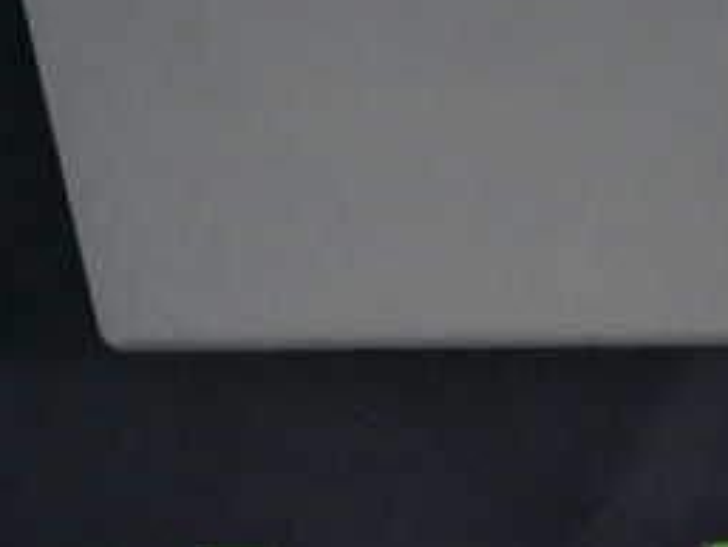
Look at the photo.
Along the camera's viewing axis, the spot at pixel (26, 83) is 19.8 centimeters out.
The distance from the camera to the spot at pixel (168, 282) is 17.1 centimeters.
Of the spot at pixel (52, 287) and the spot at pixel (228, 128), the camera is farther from the spot at pixel (52, 287).
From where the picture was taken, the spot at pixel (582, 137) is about 15.5 centimeters away.
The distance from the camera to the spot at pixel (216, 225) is 16.6 centimeters.
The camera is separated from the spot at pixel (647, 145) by 15.4 centimeters.
